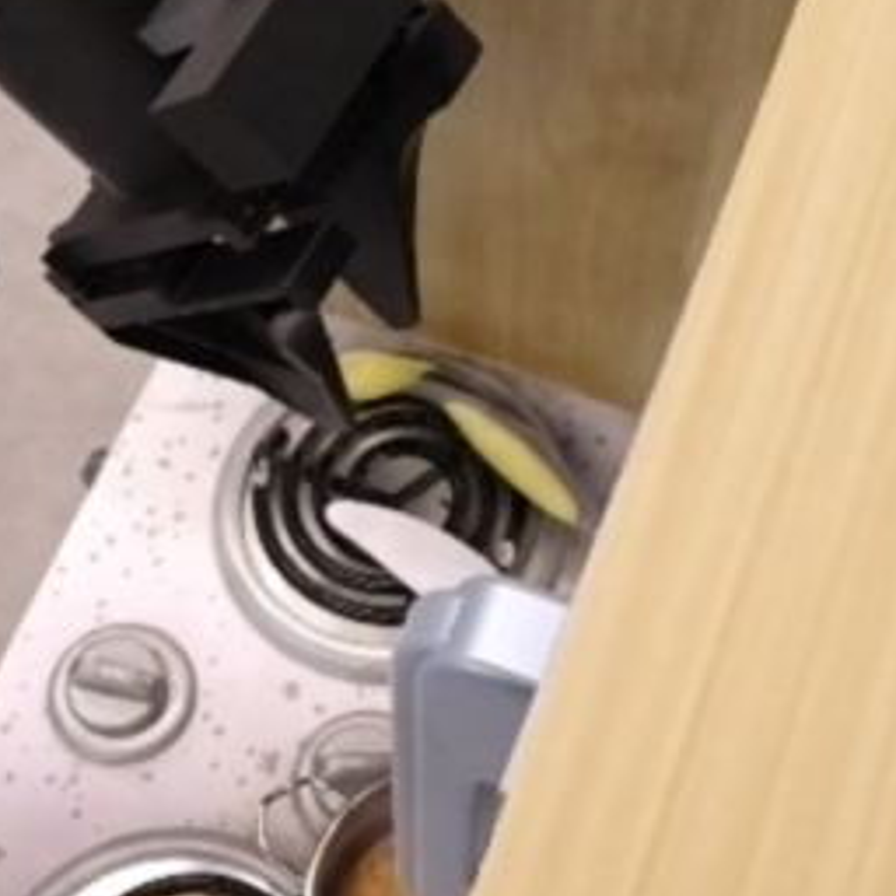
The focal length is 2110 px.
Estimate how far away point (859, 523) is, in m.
0.30
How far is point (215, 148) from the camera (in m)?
0.42
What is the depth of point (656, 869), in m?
0.27
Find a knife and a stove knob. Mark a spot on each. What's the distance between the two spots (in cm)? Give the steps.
Knife: pixel (400, 533), depth ≈ 76.7 cm
Stove knob: pixel (106, 673), depth ≈ 74.4 cm
Gap across the image ≈ 11.4 cm
Depth gap = 76.7 − 74.4 = 2.3 cm
Total distance = √(gap across the image² + depth gap²) = √(11.4² + 2.3²) = 11.6 cm
